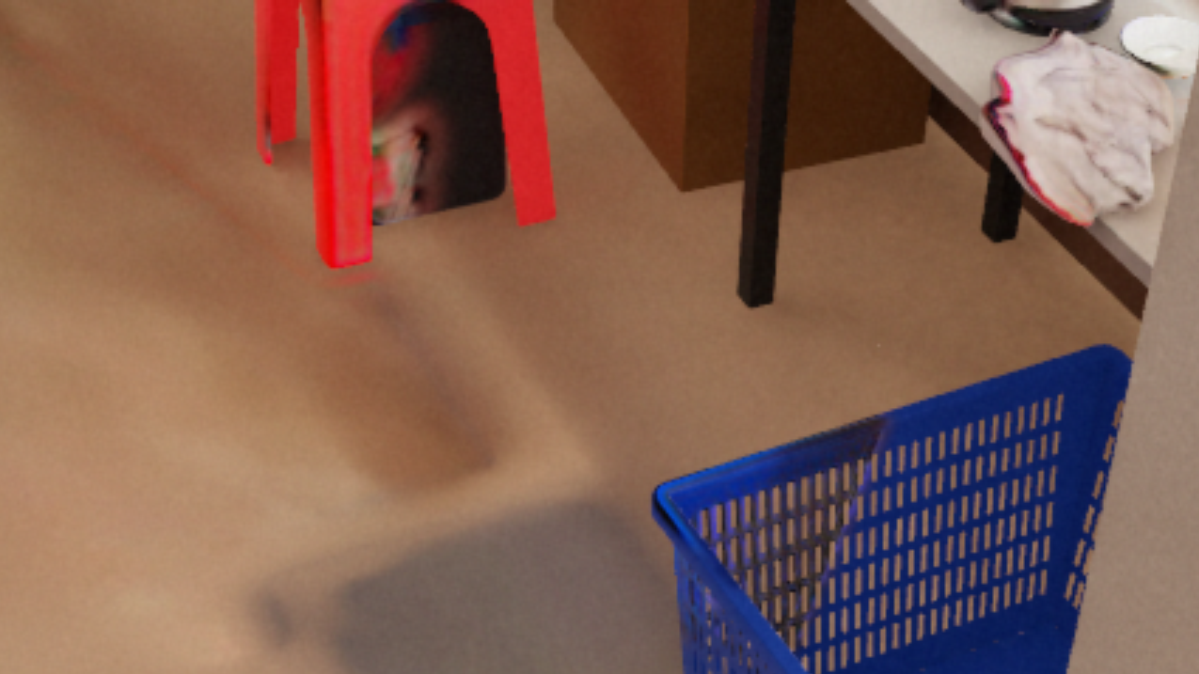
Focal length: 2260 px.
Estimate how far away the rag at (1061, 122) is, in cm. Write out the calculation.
Real size: about 17.7 cm
Edge pixels: (990, 92), (1150, 160)
Size in the image = sqrt((1150 - 990)^2 + (160 - 92)^2) = 174 px
Depth = focal length * real size / size in the image = 2260 * 17.7 / 174 = 229.9 cm
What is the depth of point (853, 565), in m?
2.553
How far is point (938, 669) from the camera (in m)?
2.728
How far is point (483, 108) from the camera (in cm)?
325.9
